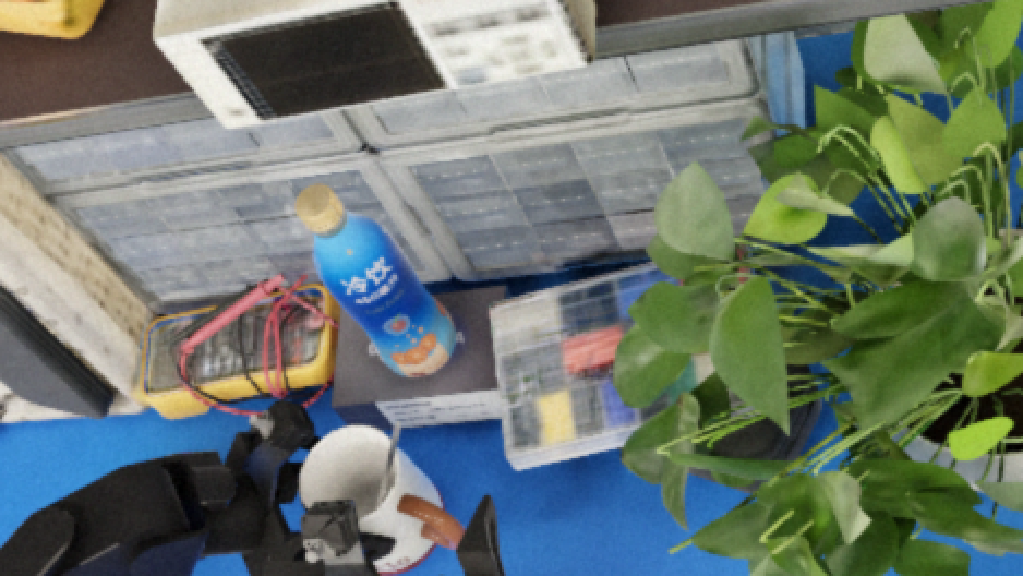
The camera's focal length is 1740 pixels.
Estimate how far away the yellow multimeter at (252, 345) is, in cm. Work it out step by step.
Physical size ≈ 16.8 cm
Edges: (139, 387), (324, 319)
Apparent size = √((324 − 139)² + (387 − 319)²) = 197 px
Depth = focal length × physical size / apparent size = 1740 × 16.8 / 197 = 148.4 cm
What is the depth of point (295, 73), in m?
0.897
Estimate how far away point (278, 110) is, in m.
0.928
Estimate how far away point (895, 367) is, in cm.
102.0
